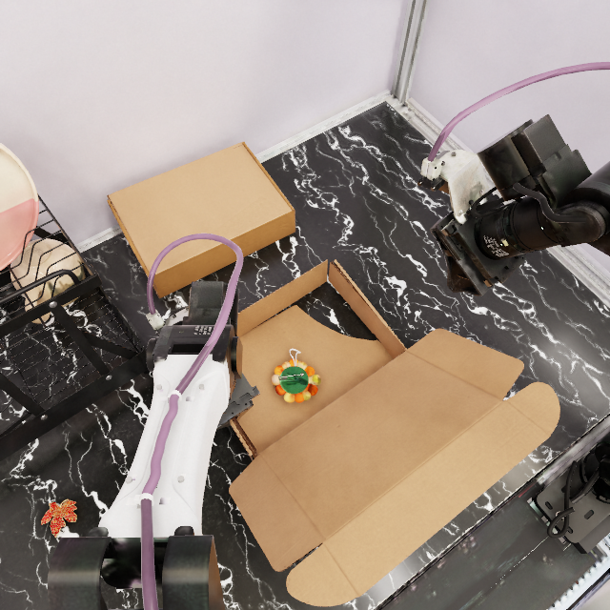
<question>How far from the spot at pixel (335, 29) is the open brown cardboard box at pixel (314, 470)? Don't use digits.</question>
<answer>Seventy-six centimetres</answer>
<question>Depth reading at the black dish rack at pixel (7, 436)? Don't use digits.</question>
<answer>Sixty-six centimetres</answer>
<question>Quick check: how far is the small orange maple leaf at pixel (71, 518) from the black dish rack at pixel (7, 436)? Don't use digits.</question>
<answer>Fourteen centimetres</answer>
<question>What depth does the camera see the open brown cardboard box at pixel (314, 470) at? Don't use digits.</question>
<answer>Sixty centimetres</answer>
<question>Distance from the spot at pixel (309, 494) to the spot at pixel (453, 137)? Don't use digits.</question>
<answer>Eighty centimetres</answer>
<question>Is the gap between the camera and the small orange maple leaf at pixel (71, 518) smaller than 40 centimetres?</question>
<answer>No</answer>
